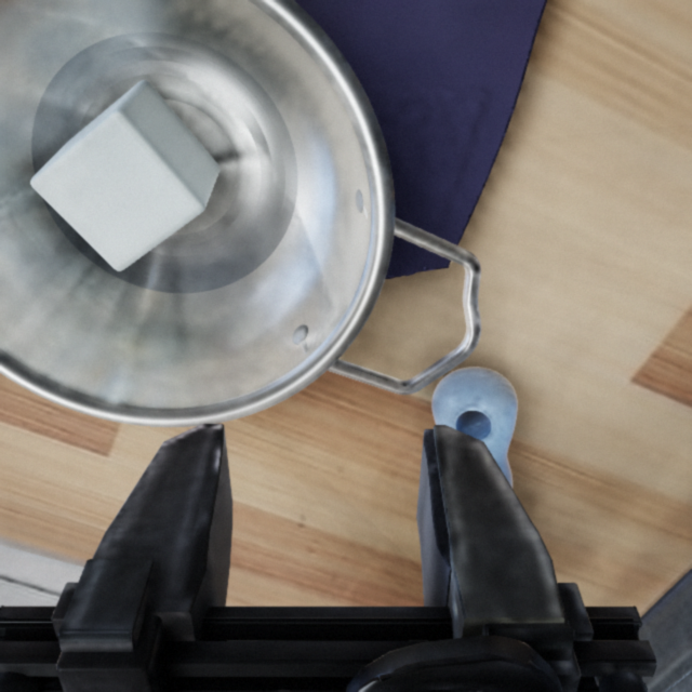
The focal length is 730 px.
If you measured straight from the point at (390,111) to the point at (196,505) with a ruler, what would you get? Report lengths in cm.
Answer:
Around 9.2 cm, point to point.
i need the depth for the point at (224,572)
Report lengths in cm.
Answer:
About 13.2 cm from the camera.
Distance from the point at (167,484) to the point at (667,96)? Report lengths in cm.
Answer:
Roughly 13.8 cm in a straight line.
Between the point at (224,572) and the point at (229,17), what's the distance? Report lengths in cm.
Answer:
The distance is about 10.3 cm.
Find the distance between the point at (667,96) and the camera. Report lengths in cm.
Answer:
Roughly 16.8 cm.
Quick one: depth of the point at (167,484)? Report lengths in cm.
Answer:
I'd estimate 12.6 cm.
Is the point at (229,17) further back in the scene than the point at (518,249)? Reply YES or NO.
Answer:
NO
